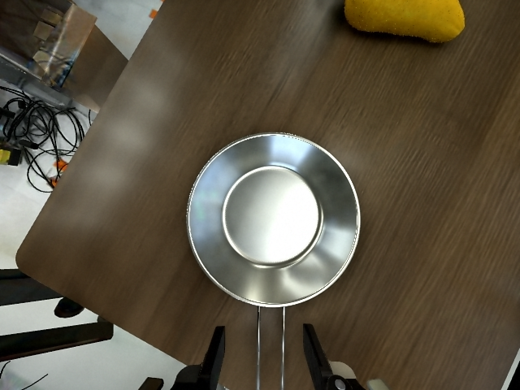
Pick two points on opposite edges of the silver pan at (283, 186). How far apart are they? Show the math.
Actual size ≈ 12.5 cm
Edges: (216, 285), (360, 217)
Size in pixels = √((360 - 216)² + (285 - 217)²) = 159 px
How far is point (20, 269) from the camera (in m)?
0.151
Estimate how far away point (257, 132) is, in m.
0.156
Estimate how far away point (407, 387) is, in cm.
14.5
